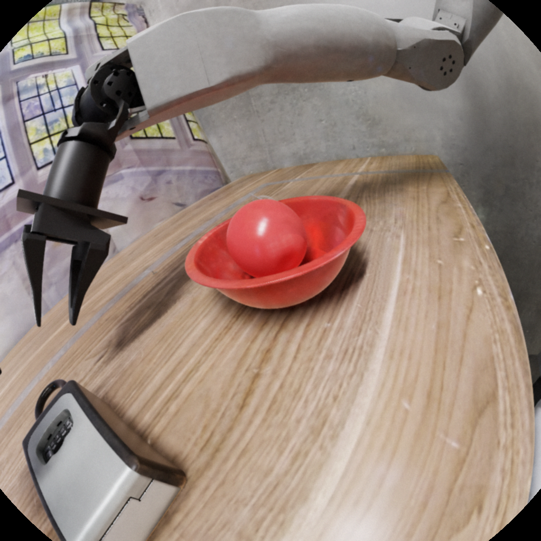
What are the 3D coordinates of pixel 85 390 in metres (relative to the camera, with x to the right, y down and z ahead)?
(-0.147, 0.095, 0.133)

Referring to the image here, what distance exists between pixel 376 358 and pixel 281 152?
82.1 centimetres

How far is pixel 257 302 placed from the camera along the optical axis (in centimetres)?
17.6

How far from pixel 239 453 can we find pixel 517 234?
3.115 feet

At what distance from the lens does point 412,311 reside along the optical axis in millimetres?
154

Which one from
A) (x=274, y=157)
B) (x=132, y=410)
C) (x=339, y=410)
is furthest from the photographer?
(x=274, y=157)

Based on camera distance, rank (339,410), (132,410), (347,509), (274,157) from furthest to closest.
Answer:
(274,157)
(132,410)
(339,410)
(347,509)

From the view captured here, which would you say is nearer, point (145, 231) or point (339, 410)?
point (339, 410)

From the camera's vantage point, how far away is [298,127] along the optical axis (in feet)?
2.322

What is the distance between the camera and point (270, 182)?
25.92 inches

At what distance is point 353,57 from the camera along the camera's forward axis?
0.541 ft

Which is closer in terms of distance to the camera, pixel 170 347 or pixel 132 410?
pixel 132 410

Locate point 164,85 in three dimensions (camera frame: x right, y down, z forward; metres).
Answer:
(-0.090, -0.157, 0.146)

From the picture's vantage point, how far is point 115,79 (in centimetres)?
13.3

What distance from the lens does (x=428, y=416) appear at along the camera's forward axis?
9.1 cm

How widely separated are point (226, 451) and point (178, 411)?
0.050 meters

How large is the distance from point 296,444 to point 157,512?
90 millimetres

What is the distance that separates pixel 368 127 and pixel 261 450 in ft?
2.588

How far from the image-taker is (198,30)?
122 mm

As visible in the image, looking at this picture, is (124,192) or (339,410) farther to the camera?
(124,192)

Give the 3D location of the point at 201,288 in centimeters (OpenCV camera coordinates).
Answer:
(-8.1, 2.1, 26.9)

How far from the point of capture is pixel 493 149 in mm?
416

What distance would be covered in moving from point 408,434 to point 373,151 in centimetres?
75.7
